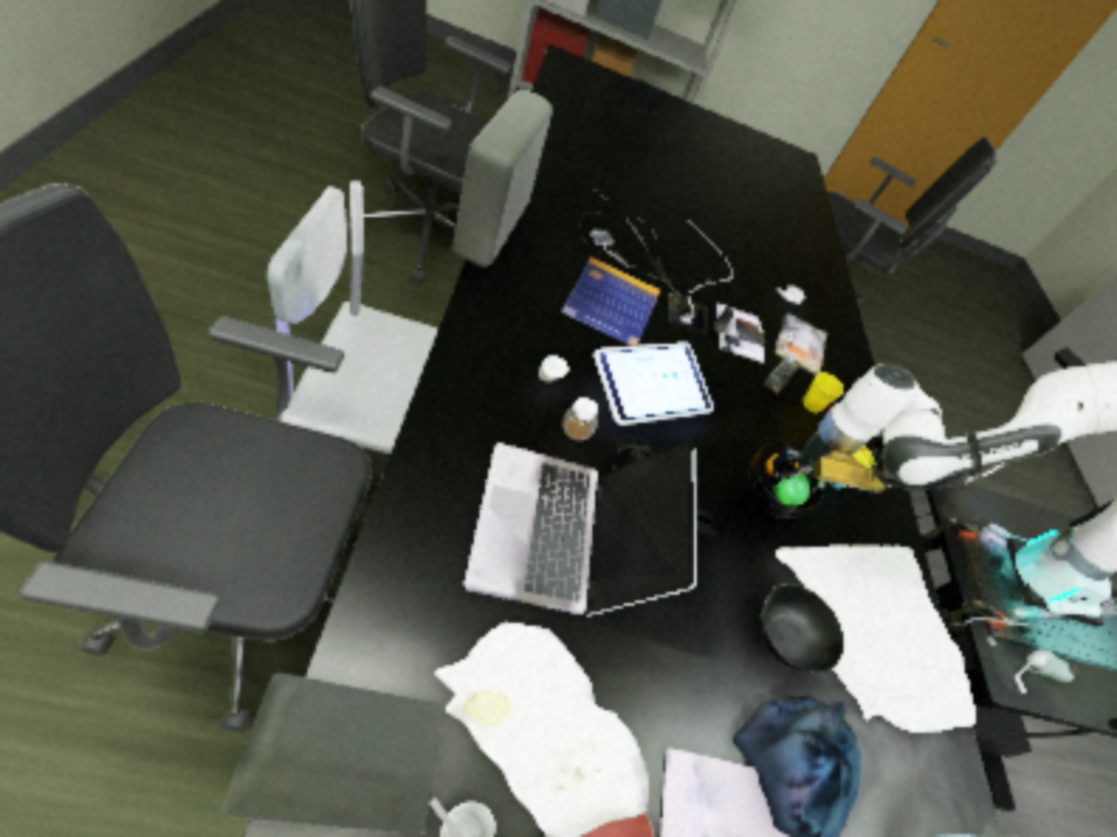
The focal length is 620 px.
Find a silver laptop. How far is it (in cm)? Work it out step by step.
Pixel: (526, 556)
Opposite edges: (477, 528), (696, 528)
Apparent size = 696 - 477 = 219 px
Actual size ≈ 38.9 cm
Depth = focal length * actual size / apparent size = 620 * 38.9 / 219 = 110.1 cm
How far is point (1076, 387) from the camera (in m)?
0.977
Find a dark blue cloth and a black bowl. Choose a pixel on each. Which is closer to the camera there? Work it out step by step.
Dark blue cloth: pixel (808, 739), depth ≈ 97.8 cm
Black bowl: pixel (805, 612), depth ≈ 123.1 cm
Depths: 97.8 < 123.1
Answer: dark blue cloth
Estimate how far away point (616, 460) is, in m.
1.327
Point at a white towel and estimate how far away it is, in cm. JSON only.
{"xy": [901, 655], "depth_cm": 125.7}
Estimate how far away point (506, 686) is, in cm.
97.4
